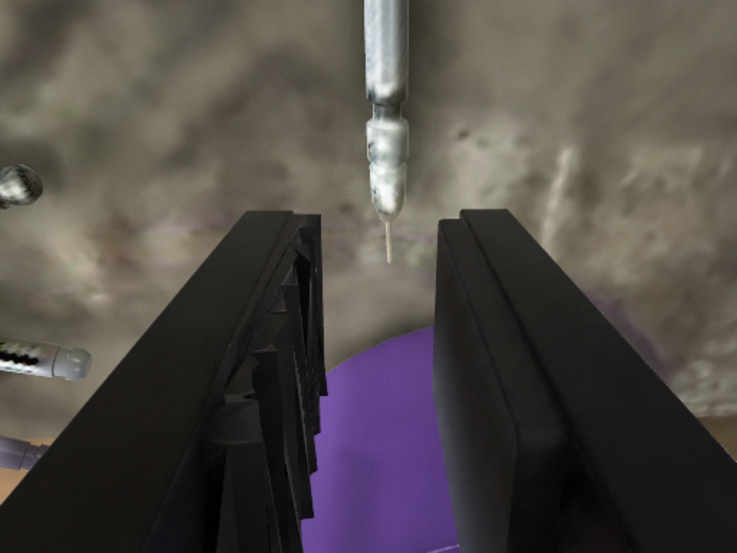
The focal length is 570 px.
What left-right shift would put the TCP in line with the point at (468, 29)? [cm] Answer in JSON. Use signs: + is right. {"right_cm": 1.7}
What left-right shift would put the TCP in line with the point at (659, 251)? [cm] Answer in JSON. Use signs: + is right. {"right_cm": 7.0}
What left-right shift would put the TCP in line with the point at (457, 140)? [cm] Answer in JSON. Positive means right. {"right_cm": 1.7}
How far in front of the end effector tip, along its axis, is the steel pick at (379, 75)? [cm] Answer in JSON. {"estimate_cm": 3.3}
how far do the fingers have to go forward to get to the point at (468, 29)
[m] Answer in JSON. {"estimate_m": 0.042}
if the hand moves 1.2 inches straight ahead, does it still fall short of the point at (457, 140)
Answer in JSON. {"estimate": true}
